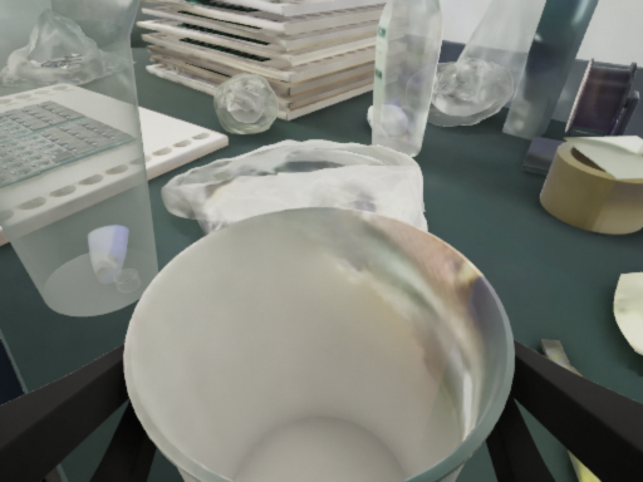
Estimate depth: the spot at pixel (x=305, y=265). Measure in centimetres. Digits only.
14.3
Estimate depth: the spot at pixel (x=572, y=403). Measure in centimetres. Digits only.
6.8
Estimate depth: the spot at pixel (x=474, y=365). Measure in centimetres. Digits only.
10.7
